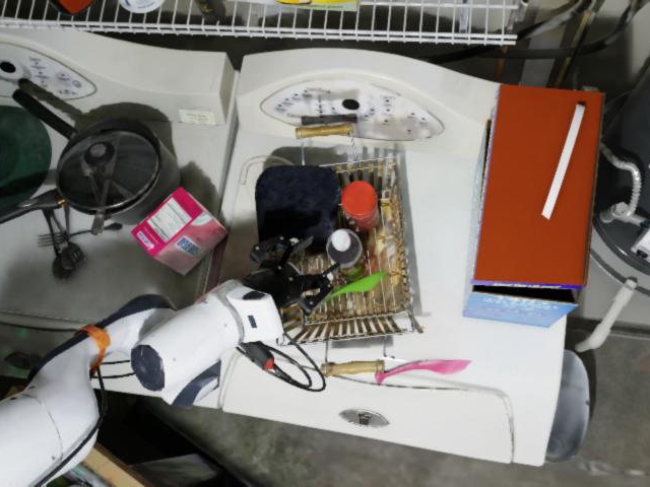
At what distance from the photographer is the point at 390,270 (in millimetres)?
1320

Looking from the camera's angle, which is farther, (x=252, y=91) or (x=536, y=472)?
(x=536, y=472)

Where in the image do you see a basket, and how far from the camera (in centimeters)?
[377, 246], 133.3 centimeters

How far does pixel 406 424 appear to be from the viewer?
1310 mm

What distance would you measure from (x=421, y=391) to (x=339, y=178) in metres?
0.42

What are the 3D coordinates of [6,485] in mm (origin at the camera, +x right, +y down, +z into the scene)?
(-334, 254, 745)

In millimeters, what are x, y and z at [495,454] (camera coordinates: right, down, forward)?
(316, 392, 1291)

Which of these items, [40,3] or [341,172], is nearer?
[341,172]

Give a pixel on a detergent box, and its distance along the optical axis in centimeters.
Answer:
(516,285), 101.9 centimeters

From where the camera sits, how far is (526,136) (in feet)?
3.45

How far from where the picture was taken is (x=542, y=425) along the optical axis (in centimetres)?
126.0

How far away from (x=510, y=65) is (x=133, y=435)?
5.217ft

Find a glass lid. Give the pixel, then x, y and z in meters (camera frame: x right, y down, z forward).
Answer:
[120, 181], at (-0.363, -0.111, 1.253)

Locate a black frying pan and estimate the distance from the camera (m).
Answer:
(106,125), 1.341 m

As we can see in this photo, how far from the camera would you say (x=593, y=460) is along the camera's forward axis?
6.720 feet

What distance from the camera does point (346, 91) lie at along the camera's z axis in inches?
50.90

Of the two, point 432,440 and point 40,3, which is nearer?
point 432,440

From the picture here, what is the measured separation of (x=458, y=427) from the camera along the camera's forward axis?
1.29 meters

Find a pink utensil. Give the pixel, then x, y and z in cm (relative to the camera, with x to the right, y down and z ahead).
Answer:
(450, 368), at (22.8, 22.8, 126.4)

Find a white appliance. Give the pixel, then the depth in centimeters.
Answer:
(450, 419), 129.0 centimeters

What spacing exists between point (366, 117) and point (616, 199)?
652mm

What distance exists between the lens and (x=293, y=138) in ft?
4.63

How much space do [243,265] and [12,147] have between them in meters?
0.56
